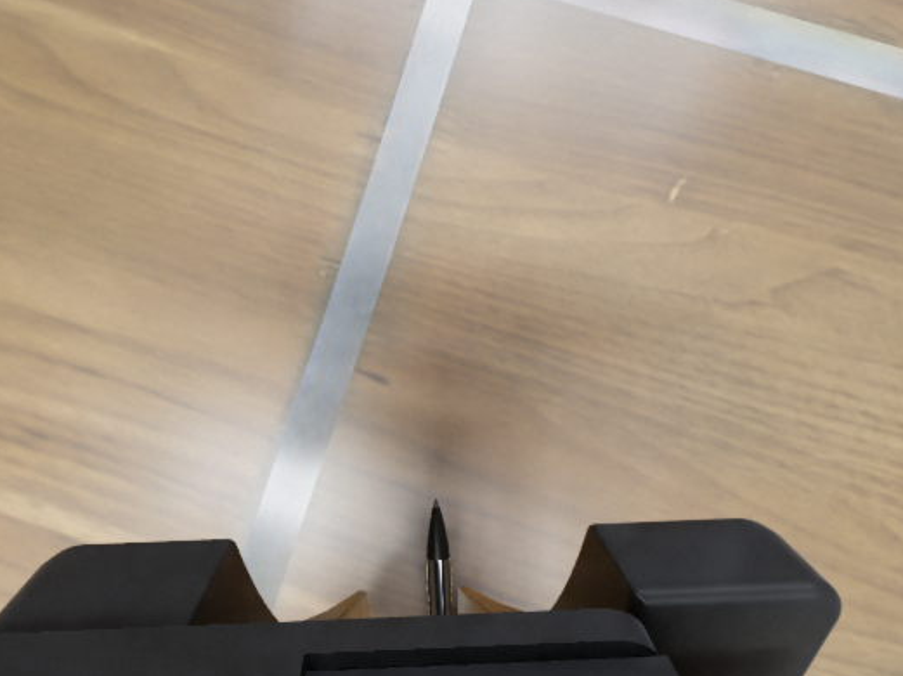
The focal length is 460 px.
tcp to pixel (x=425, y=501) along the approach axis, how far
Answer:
2.2 centimeters
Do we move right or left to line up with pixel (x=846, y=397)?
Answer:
right
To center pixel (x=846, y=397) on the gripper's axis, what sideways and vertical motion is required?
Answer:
15.5 centimeters to the right / 5.5 centimeters up
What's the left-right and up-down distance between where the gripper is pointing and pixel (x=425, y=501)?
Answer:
0.5 centimeters to the right / 2.3 centimeters up
